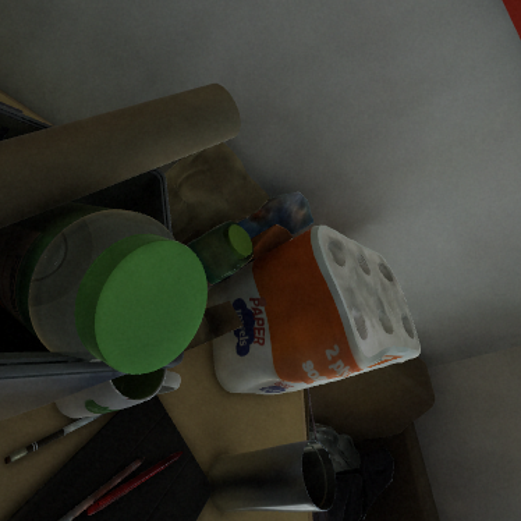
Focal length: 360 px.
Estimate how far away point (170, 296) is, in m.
0.171
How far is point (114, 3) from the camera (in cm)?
53.6
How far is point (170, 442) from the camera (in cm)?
54.3
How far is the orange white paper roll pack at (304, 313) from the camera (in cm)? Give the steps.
True size ≈ 23.3 cm
Edge pixels: (284, 242), (324, 382)
Size in pixels = √((324 - 284)² + (382 - 242)²) = 146 px
Distance = focal length × true size / size in pixels = 360 × 23.3 / 146 = 57.5 cm
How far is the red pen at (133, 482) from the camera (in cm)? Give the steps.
True size ≈ 14.8 cm
Edge pixels: (86, 513), (182, 451)
Size in pixels = √((182 - 86)² + (513 - 451)²) = 114 px
Distance = focal length × true size / size in pixels = 360 × 14.8 / 114 = 46.7 cm
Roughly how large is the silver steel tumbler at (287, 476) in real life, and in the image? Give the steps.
True size ≈ 19.4 cm
Edge pixels: (210, 483), (335, 473)
Size in pixels = √((335 - 210)² + (483 - 473)²) = 125 px
